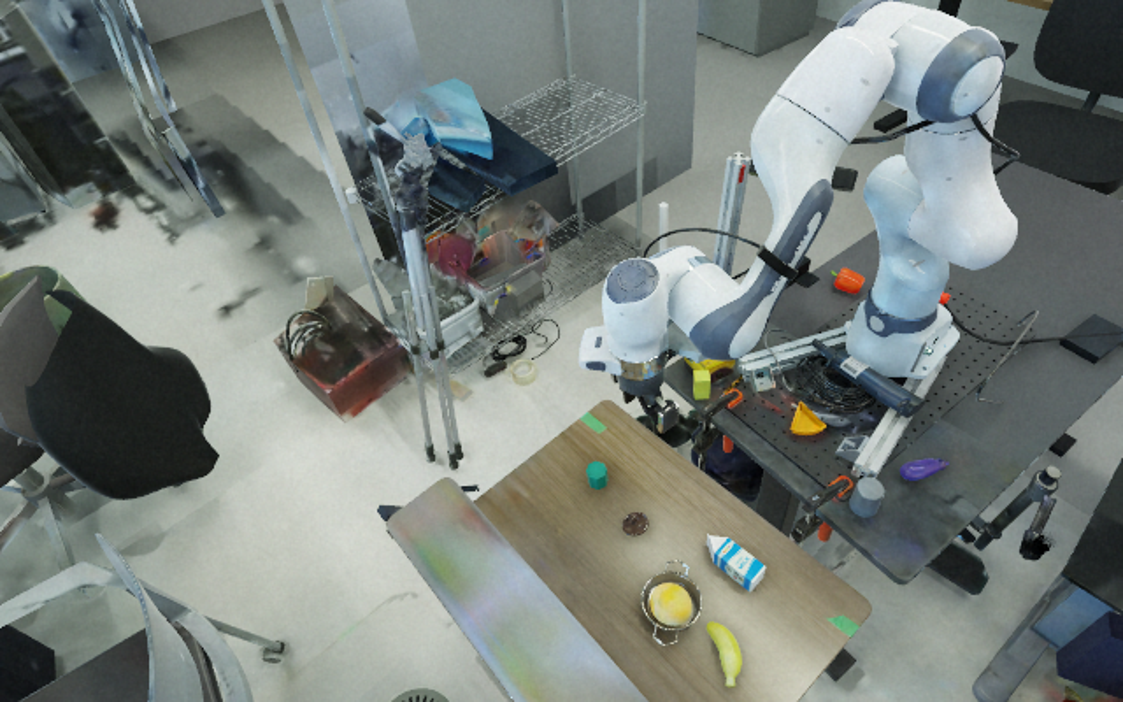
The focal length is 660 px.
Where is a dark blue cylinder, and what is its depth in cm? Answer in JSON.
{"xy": [908, 408], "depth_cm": 119.0}
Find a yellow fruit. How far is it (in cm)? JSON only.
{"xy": [678, 611], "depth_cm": 103.2}
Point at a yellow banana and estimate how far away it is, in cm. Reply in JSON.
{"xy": [720, 634], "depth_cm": 103.2}
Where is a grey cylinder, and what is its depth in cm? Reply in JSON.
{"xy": [867, 502], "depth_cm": 111.0}
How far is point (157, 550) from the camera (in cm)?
207.7
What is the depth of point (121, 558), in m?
1.166
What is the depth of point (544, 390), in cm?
235.2
